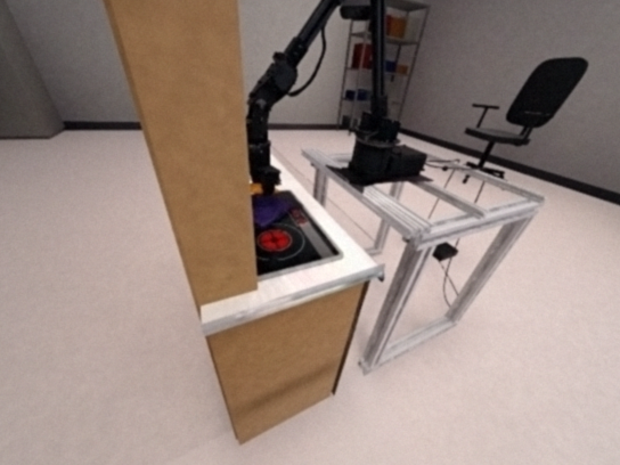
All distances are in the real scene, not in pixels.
Compute the norm of the vector from the point at (187, 149) to the point at (487, 278).
=> 919 mm.
The point at (324, 227) and the point at (487, 278): which of them is farther from the lens?
=> The point at (487, 278).
How far would I have to move to get from the point at (266, 412) to the point at (375, 98) in a straight line?
=> 746 mm.
Please tell me the depth of the point at (266, 412) as seen from the camera.
=> 549 mm.
Under 600 mm from the camera, the point at (286, 80)? (Y/N)
=> Y.
Distance of the point at (375, 98) from the lens?
=> 464 mm.
Can you tell how far the point at (187, 149) is from the camera?
=> 190 mm.
Does the point at (178, 109) sit beyond the 70 mm mark from the camera? (Y/N)
=> Y.
